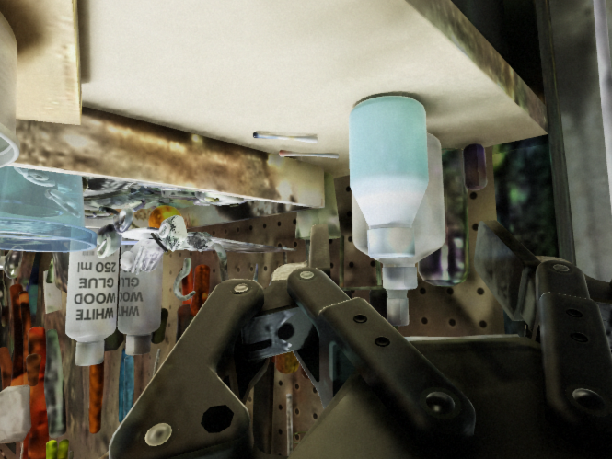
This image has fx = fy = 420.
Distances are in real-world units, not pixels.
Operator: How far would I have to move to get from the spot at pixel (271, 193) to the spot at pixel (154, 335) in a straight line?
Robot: Estimated: 39.1 centimetres.
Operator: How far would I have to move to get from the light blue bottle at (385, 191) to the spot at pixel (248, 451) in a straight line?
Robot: Estimated: 14.5 centimetres.
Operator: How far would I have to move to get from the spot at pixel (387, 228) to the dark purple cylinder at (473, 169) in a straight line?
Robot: Estimated: 11.2 centimetres.
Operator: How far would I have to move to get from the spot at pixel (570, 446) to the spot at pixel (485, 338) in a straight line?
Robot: Estimated: 2.9 centimetres.
